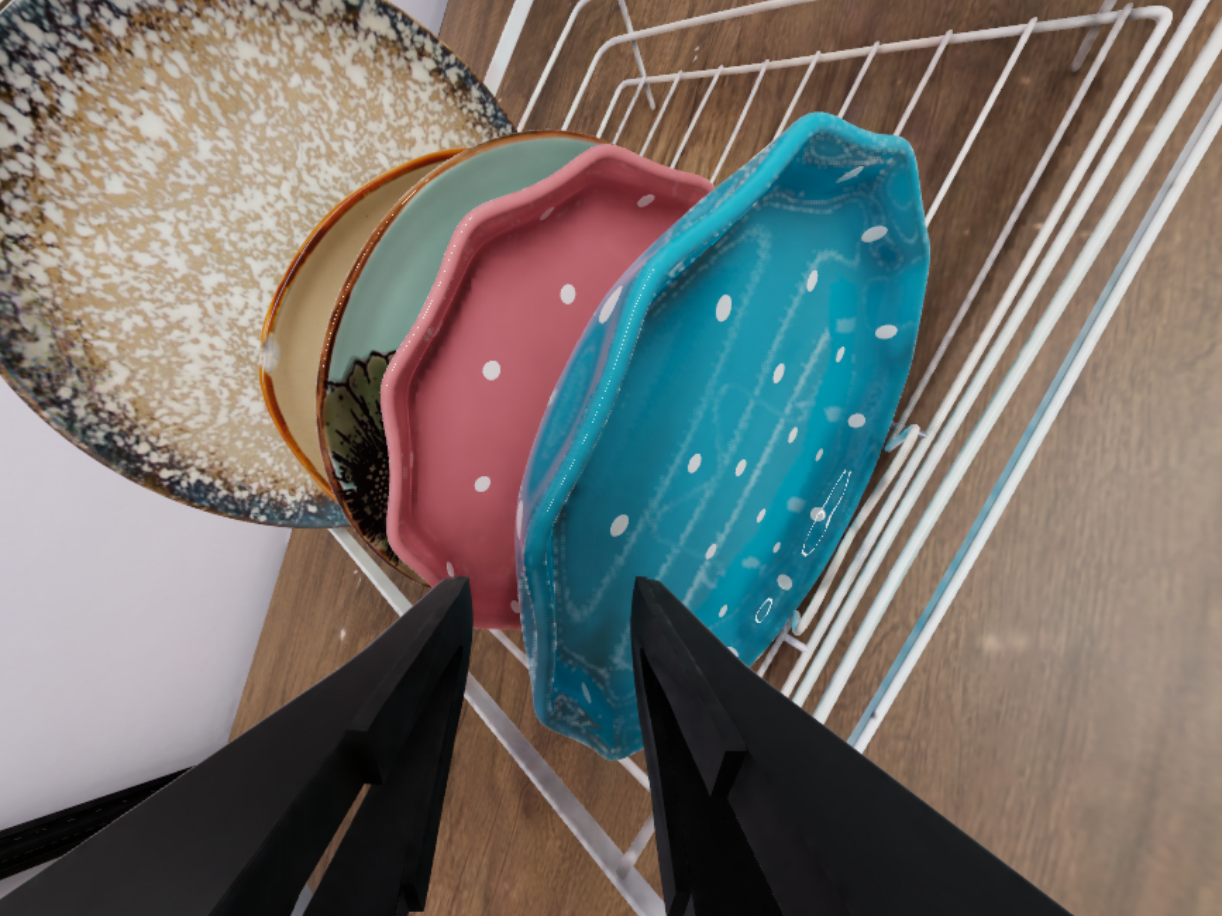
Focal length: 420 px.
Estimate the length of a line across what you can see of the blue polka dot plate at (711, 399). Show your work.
True span: about 16.1 cm
Opposite edges: (562, 733), (864, 129)
Span in the image = sqrt((864 - 562)^2 + (733 - 129)^2) = 675 px
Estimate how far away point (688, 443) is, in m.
0.12
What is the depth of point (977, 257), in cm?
20.5
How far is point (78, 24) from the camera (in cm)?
14.9
